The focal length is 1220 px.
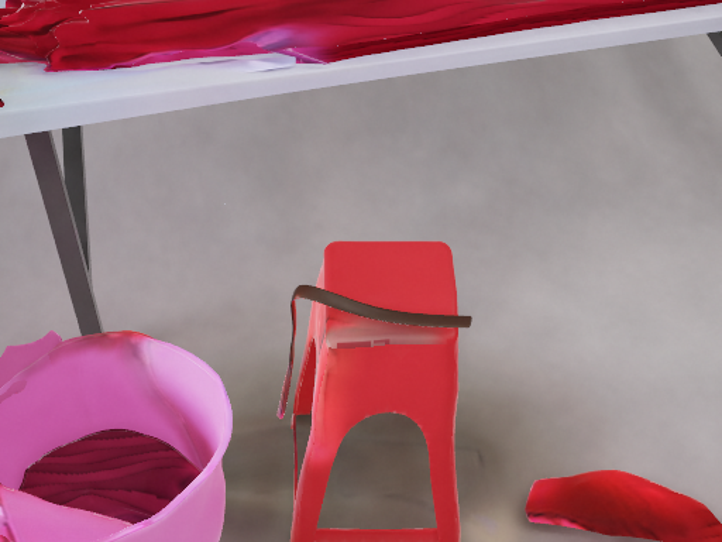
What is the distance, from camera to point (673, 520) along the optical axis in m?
2.15

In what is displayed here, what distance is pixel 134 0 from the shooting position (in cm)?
191.8

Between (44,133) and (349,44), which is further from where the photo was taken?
(44,133)

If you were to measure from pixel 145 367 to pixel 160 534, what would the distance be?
0.34 metres

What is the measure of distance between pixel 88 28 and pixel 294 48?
32.3 cm

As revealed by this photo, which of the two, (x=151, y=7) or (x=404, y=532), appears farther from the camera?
(x=404, y=532)

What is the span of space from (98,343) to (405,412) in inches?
20.81

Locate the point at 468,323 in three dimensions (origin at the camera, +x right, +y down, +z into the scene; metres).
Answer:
(0.157, 0.077, 1.768)

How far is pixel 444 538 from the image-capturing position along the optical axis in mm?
2081

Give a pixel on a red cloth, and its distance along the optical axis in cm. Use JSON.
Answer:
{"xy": [609, 500], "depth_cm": 214.8}

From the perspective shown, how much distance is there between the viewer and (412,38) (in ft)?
6.21

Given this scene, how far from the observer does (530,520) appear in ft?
7.13

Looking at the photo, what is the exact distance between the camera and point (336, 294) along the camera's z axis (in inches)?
70.78

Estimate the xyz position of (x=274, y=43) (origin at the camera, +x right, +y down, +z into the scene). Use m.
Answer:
(-0.133, -0.349, 1.865)

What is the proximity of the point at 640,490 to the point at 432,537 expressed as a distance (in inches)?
15.50

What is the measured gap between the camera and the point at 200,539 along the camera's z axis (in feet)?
6.27

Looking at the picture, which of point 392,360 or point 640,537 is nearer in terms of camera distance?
point 392,360

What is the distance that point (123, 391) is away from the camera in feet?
6.82
